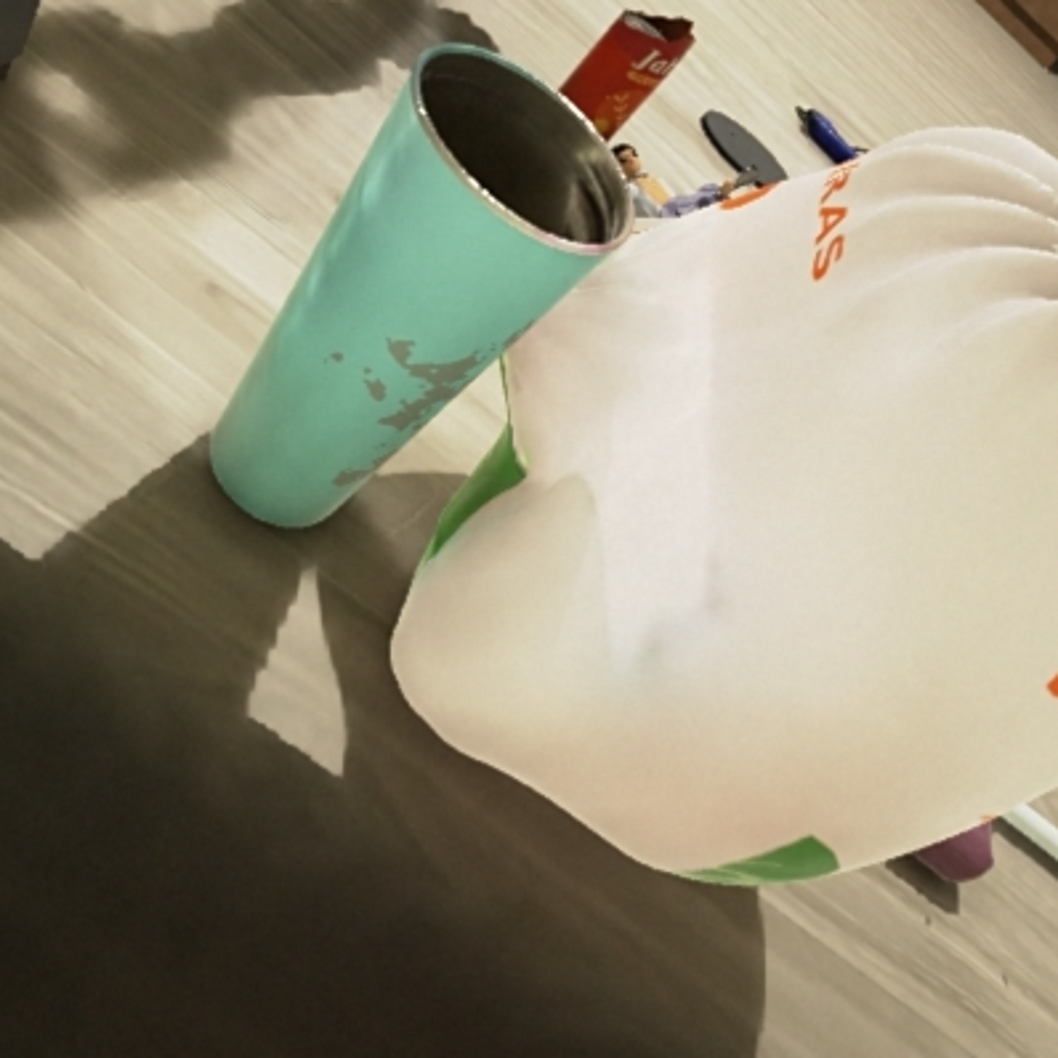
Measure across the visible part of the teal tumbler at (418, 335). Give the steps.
True span ≈ 20.9 cm
Edge pixels: (315, 523), (555, 90)
Span in pixels = √((555 − 315)² + (523 − 90)²) = 495 px
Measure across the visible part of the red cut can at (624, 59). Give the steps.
True span ≈ 5.6 cm
Edge pixels: (600, 37), (656, 88)
Span in pixels = √((656 − 600)² + (88 − 37)²) = 76 px
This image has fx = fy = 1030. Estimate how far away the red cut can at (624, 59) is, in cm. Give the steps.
Distance = focal length × true span / span in pixels = 1030 × 5.6 / 76 = 75.9 cm
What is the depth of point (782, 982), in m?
0.48
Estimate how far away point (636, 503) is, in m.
0.36
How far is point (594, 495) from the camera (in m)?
0.38
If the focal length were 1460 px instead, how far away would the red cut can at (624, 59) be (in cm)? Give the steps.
Distance = focal length × true span / span in pixels = 1460 × 5.6 / 76 = 107.6 cm
